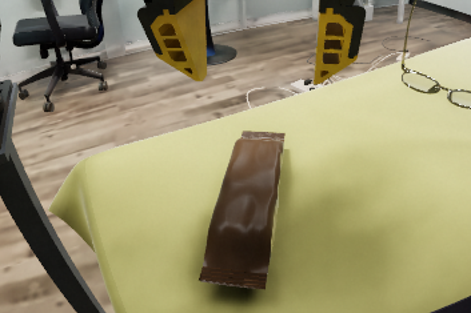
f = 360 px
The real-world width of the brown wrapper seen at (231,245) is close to forty-three millimetres.
